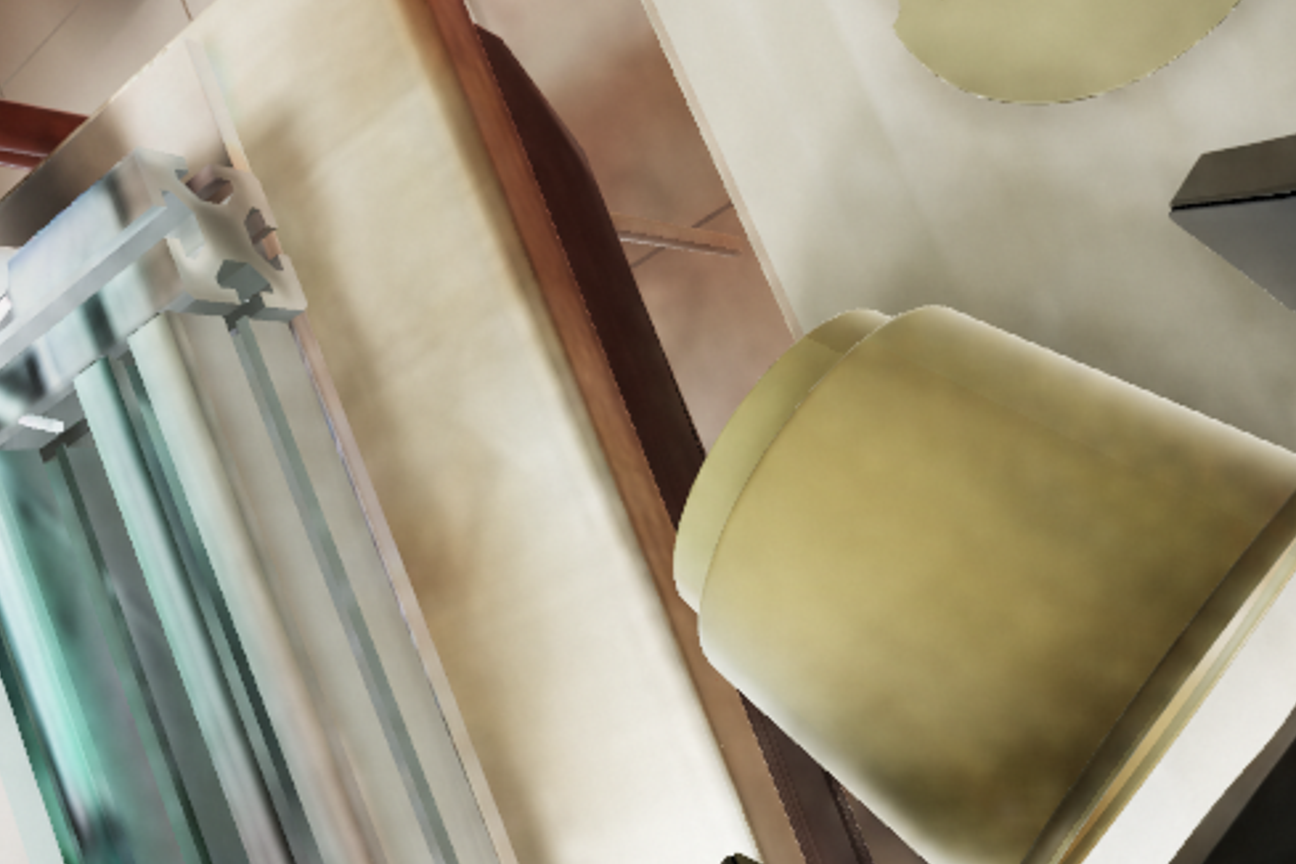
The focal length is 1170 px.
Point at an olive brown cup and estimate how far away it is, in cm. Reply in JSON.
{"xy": [992, 594], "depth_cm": 12.2}
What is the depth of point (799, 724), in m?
0.15
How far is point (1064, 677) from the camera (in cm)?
11.7
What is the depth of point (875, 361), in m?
0.14
